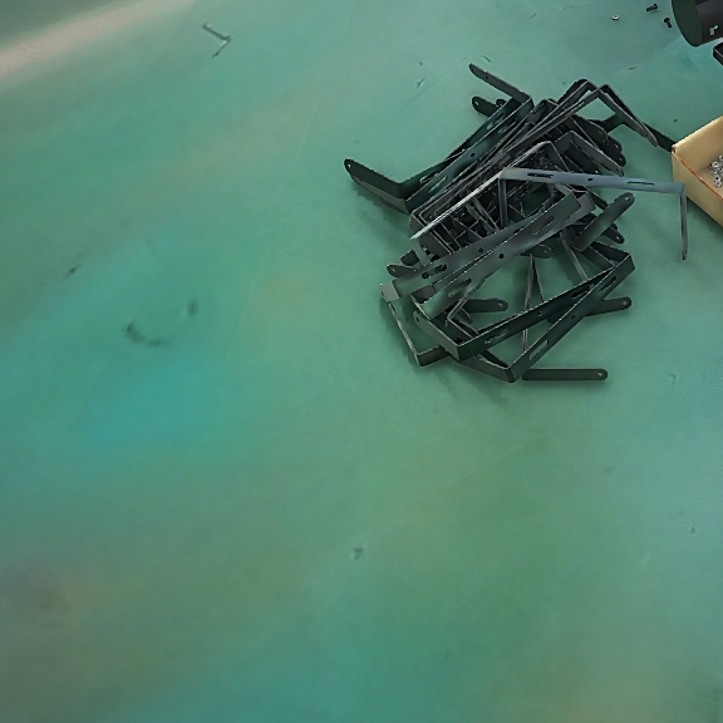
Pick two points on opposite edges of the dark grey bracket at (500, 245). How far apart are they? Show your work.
True size ~ 17.6 cm
Endpoints: (419, 307), (572, 192)
Size in the image = sqrt((572 - 419)**2 + (307 - 192)**2) = 191 px
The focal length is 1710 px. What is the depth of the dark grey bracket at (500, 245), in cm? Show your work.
Distance from the camera = focal length * true size / size in the image = 1710 * 17.6 / 191 = 157.6 cm
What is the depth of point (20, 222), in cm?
179.5
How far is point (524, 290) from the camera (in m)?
1.63
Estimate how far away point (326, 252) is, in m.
1.70
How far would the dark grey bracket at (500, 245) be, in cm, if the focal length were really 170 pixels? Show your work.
Distance from the camera = focal length * true size / size in the image = 170 * 17.6 / 191 = 15.7 cm
